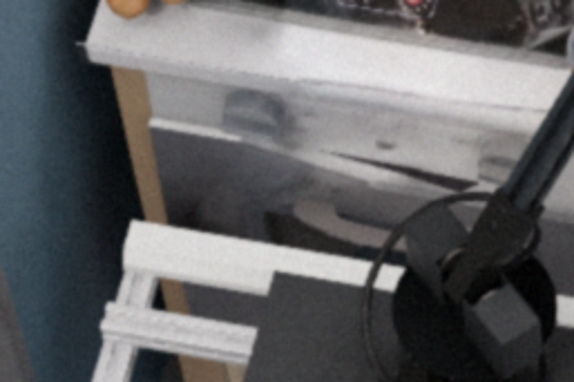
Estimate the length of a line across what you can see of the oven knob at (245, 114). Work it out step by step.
Physical size ≈ 4.1 cm
Endpoints: (223, 110), (283, 122)
Apparent size = √((283 - 223)² + (122 - 110)²) = 61 px
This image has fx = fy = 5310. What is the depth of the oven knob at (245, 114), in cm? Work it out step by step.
Depth = focal length × physical size / apparent size = 5310 × 4.1 / 61 = 356.9 cm
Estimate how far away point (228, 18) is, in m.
3.590
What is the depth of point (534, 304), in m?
3.396
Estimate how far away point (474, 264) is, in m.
3.342
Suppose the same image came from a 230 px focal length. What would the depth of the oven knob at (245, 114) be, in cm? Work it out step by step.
Depth = focal length × physical size / apparent size = 230 × 4.1 / 61 = 15.5 cm
